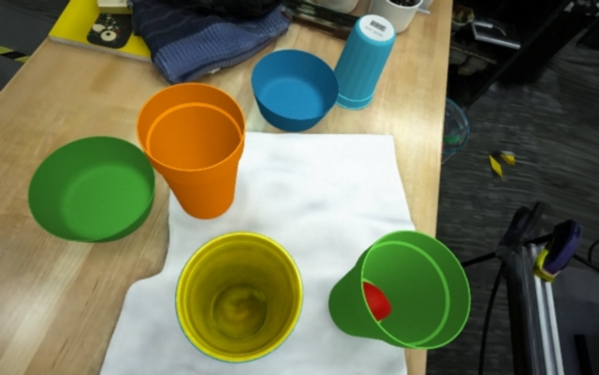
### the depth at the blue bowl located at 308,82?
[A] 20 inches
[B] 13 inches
[A] 20 inches

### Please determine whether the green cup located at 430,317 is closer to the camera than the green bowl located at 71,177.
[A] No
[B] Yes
[B] Yes

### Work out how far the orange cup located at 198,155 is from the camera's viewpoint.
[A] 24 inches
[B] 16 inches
[B] 16 inches

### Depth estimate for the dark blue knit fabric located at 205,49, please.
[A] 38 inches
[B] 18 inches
[B] 18 inches

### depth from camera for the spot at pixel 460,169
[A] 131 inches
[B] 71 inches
[B] 71 inches

